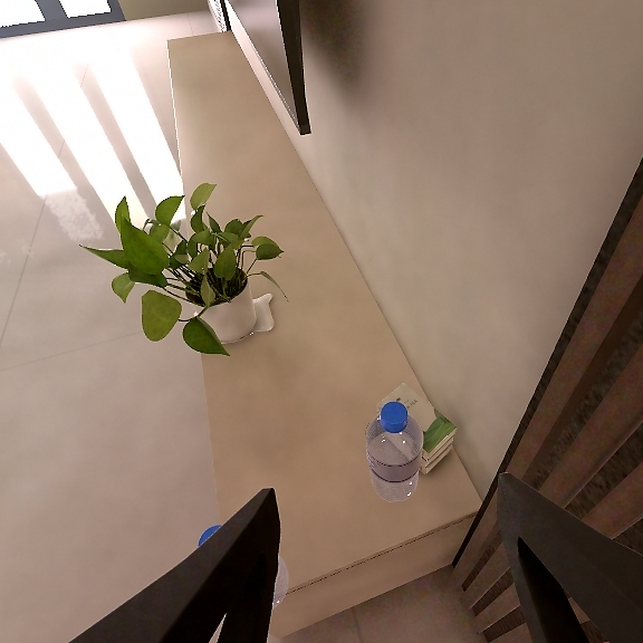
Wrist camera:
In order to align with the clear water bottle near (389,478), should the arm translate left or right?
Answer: Looks like right.
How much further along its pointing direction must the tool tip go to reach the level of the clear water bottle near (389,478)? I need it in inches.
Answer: Around 12.2 in forward.
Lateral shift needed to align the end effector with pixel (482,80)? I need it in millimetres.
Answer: Approximately 82 mm to the right.
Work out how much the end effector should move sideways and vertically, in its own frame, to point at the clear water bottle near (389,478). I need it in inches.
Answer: The gripper should go 1.0 in to the right and 10.2 in down.
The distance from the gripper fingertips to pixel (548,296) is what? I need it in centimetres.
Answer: Pixel (548,296) is 24.0 cm away.
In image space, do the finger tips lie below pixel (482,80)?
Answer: Yes.
